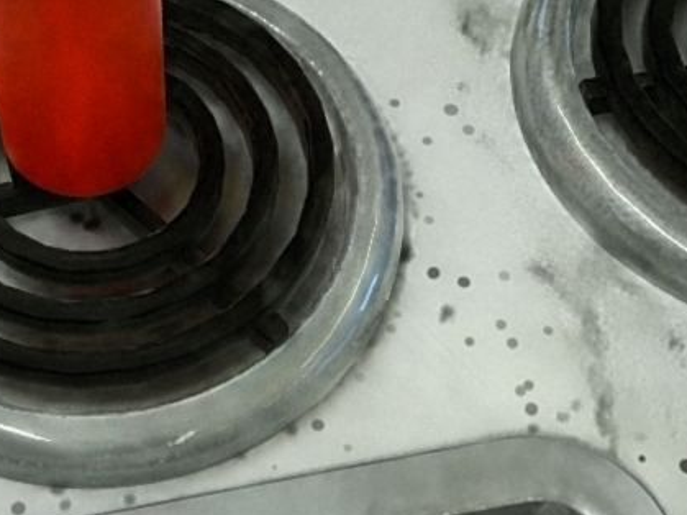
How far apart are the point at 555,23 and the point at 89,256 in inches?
4.89

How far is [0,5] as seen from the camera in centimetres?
22.3

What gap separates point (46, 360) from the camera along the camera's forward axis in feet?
0.818

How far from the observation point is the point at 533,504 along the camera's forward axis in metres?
0.264

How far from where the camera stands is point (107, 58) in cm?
23.5

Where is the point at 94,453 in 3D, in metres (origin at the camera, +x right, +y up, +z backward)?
(-0.049, -0.038, -0.250)

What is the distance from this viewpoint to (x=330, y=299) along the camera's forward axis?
27.1 cm

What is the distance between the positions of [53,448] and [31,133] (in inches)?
2.42

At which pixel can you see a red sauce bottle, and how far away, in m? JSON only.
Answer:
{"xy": [59, 63], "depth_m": 0.232}

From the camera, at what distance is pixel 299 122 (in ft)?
0.946

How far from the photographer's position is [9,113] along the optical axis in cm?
25.2

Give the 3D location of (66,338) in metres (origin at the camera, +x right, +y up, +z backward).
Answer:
(-0.057, -0.017, -0.266)

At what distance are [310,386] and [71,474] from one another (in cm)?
5.1

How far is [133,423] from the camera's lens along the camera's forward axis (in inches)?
9.92
